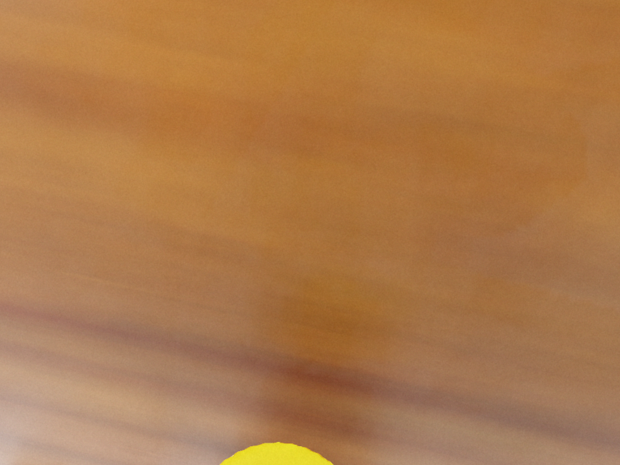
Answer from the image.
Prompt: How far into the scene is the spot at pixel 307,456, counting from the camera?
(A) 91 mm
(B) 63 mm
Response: (A)

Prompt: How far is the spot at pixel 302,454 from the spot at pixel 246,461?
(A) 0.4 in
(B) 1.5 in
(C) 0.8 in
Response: (A)

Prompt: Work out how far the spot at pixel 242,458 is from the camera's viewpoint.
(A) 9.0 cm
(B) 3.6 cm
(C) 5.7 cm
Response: (A)

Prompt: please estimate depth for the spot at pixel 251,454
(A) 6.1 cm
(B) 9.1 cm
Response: (B)

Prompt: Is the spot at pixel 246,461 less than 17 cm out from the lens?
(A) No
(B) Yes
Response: (B)

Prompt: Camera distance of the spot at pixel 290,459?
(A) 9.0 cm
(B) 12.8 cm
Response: (A)

